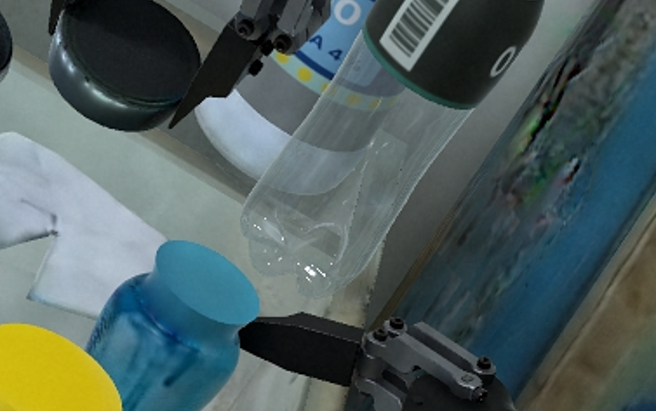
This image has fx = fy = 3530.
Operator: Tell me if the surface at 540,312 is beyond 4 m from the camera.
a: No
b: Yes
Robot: a
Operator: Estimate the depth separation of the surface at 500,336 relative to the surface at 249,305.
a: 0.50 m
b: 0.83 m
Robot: a
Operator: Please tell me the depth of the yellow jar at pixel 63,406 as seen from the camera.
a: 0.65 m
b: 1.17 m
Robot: b
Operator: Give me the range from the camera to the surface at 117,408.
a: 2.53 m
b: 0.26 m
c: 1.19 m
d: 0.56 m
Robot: c
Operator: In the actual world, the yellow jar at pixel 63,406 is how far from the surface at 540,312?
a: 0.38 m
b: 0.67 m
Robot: b
